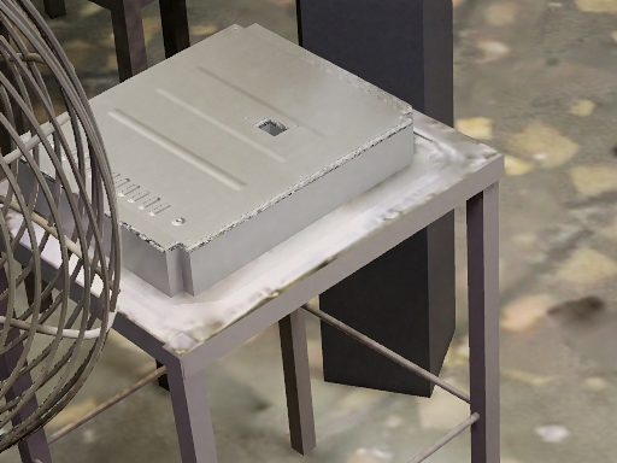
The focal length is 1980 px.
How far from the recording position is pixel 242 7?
10.822 ft

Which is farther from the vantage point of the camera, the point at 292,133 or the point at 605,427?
the point at 605,427

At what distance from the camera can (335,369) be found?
2.514m

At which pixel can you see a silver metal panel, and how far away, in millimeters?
(212, 180), 1746 millimeters

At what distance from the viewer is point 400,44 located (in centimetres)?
219.2

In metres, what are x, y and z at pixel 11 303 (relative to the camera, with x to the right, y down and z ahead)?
(-0.185, 0.045, 1.235)

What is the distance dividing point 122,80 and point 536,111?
930 mm

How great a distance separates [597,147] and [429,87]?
73.6 cm

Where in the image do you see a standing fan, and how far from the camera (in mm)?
(19, 127), 1223 mm

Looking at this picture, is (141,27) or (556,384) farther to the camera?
(556,384)

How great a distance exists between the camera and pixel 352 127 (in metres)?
1.806

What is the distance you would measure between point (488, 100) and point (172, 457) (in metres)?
0.886

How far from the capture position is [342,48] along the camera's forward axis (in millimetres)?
2218

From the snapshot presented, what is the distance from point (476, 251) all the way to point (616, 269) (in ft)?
2.649

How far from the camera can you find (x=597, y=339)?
2574 millimetres

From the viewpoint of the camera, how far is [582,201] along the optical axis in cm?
281.5

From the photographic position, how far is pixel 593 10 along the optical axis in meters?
3.234

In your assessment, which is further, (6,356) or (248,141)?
(6,356)

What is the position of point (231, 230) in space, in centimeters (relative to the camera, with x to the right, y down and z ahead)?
(-6.6, -0.1, 169.8)
